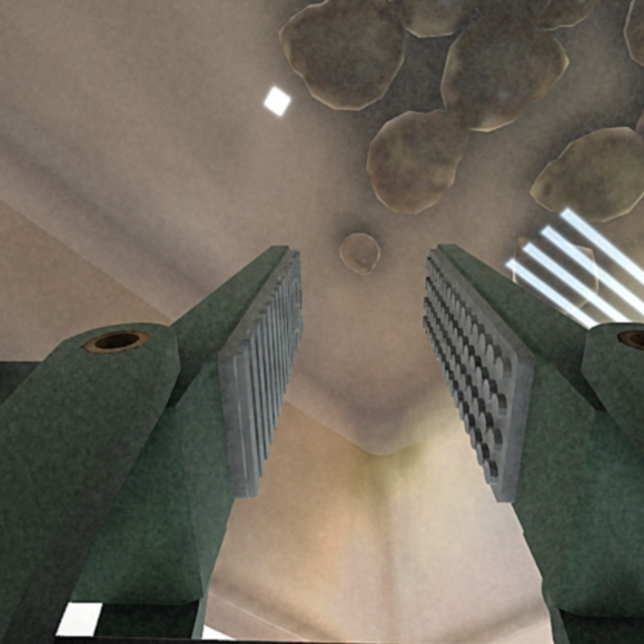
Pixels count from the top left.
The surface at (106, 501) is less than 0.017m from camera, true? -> no
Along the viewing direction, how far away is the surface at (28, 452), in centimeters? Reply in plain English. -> The z-distance from the camera to the surface at (28, 452) is 2.9cm.
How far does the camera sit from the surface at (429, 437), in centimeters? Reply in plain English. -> The surface at (429, 437) has a depth from the camera of 16.7cm.
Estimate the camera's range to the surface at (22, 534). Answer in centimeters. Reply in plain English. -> The distance between the lens and the surface at (22, 534) is 2.2cm.
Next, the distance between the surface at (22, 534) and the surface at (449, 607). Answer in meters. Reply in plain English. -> The estimated distance from the surface at (449, 607) to the surface at (22, 534) is 0.128m.
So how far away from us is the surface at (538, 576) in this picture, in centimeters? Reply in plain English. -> The estimated depth of the surface at (538, 576) from the camera is 10.9cm.
